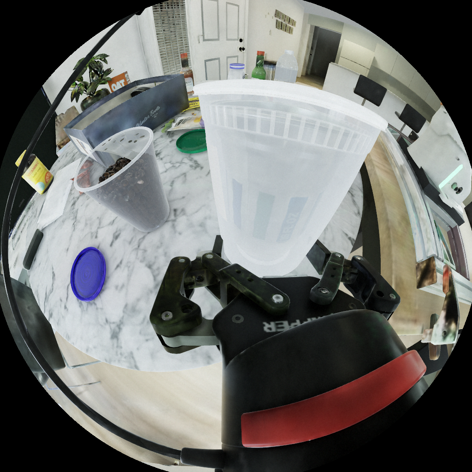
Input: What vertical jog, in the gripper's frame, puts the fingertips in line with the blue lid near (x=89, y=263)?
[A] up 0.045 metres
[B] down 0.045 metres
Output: B
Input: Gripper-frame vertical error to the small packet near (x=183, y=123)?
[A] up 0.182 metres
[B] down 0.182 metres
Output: A
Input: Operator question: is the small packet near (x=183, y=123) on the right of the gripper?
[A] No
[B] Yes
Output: A
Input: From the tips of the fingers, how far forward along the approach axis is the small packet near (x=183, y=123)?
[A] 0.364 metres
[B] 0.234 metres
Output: B
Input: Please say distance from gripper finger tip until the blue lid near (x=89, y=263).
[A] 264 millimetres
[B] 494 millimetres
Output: A
